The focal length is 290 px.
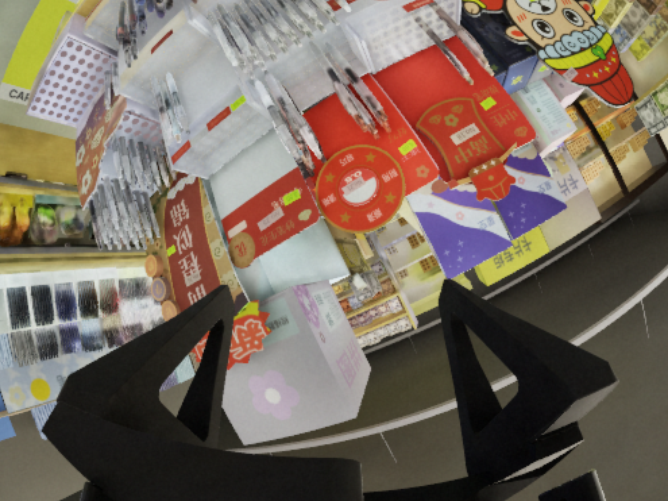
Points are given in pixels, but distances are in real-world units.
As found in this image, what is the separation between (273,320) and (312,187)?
213 mm

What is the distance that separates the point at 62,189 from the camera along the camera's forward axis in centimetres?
93.7

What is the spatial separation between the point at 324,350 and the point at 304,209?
0.633 ft

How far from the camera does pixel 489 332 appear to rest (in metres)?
0.077

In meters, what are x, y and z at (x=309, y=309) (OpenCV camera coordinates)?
(-0.035, 0.086, 0.413)

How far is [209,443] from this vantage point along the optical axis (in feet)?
0.270

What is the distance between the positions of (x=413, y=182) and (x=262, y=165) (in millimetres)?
207

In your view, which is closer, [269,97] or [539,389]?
[539,389]

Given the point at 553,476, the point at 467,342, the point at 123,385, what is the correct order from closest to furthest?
1. the point at 123,385
2. the point at 467,342
3. the point at 553,476

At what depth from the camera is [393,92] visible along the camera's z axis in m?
0.344

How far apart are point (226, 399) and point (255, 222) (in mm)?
291

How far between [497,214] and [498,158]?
199 millimetres

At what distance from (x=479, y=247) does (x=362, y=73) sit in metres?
0.342

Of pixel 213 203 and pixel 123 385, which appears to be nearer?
pixel 123 385

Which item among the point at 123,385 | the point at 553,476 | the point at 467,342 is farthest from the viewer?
the point at 553,476

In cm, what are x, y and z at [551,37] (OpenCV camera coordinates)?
(30.3, -29.6, 24.3)

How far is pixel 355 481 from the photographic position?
0.117 ft

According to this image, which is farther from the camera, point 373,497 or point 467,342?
point 467,342

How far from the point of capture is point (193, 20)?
0.821 ft

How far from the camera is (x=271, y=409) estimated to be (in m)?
0.390

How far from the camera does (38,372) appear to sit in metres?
0.678

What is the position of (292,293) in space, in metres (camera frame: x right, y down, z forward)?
(-0.057, 0.059, 0.391)

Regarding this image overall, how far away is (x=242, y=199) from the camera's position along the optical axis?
39.4 centimetres
